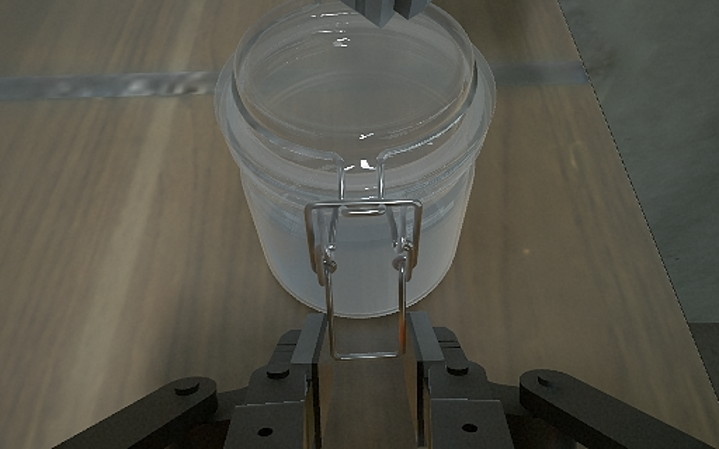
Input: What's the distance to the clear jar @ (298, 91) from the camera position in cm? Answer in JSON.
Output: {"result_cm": 13.1}
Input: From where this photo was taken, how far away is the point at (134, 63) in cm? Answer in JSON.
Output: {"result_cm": 27.8}
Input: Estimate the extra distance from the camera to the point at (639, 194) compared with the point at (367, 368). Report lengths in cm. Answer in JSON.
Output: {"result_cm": 54.4}
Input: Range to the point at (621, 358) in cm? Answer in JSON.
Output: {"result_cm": 18.2}
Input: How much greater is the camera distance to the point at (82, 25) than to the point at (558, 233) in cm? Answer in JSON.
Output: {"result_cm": 8.6}
